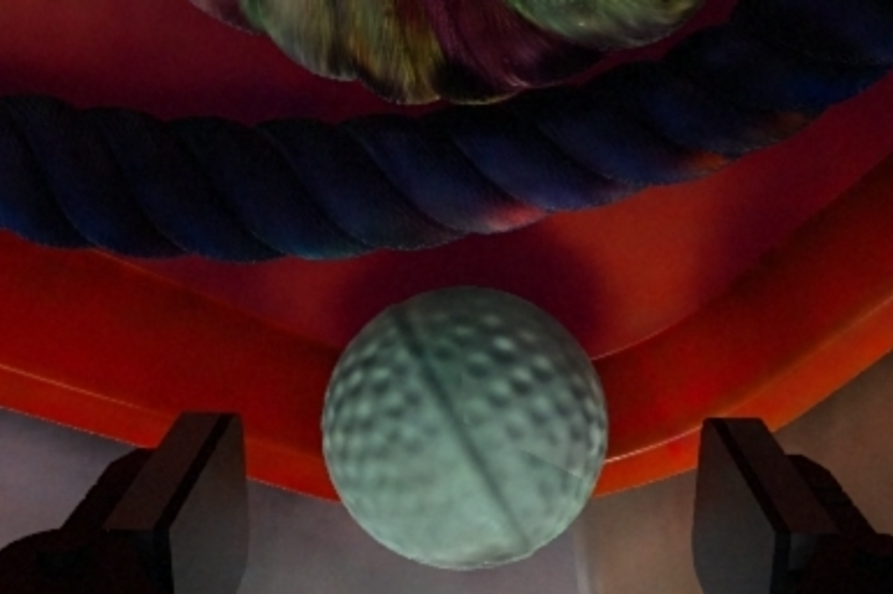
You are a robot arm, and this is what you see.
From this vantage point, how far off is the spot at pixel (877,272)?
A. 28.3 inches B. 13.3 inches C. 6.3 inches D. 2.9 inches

C. 6.3 inches

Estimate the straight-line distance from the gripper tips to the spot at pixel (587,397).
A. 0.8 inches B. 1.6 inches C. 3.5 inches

A. 0.8 inches

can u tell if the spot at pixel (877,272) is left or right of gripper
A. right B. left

A. right

